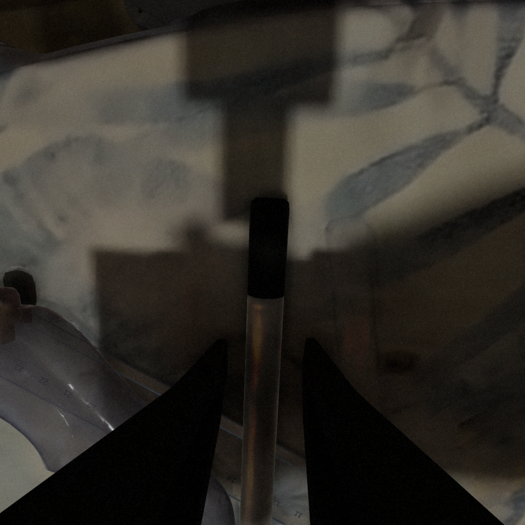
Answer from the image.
Under 9 in from my fingertips to pixel (x=236, y=0)?
Answer:
yep
For the next grasp on pixel (x=169, y=20), shift left or shift right?
Answer:
For pixel (x=169, y=20), it's left.
Which vertical way does the arm shift, in its camera's picture, to aim straight at pixel (x=257, y=230)?
Answer:
Up.
Find how much pixel (x=169, y=20) is above or below the end effector axis, per the wrist camera.
Answer:
I'd say 4 in up.
